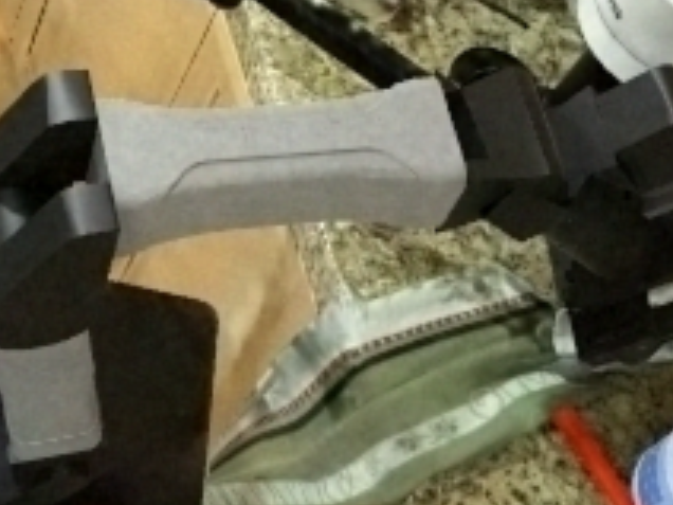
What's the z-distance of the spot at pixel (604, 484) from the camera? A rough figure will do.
around 1.3 meters
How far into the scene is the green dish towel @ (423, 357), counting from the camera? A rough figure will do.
around 1.3 meters
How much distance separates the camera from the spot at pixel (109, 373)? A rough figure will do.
around 1.2 meters
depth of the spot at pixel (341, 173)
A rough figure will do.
around 0.8 meters
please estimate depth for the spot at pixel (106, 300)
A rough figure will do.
around 1.3 meters
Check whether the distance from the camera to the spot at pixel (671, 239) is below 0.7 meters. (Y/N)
N
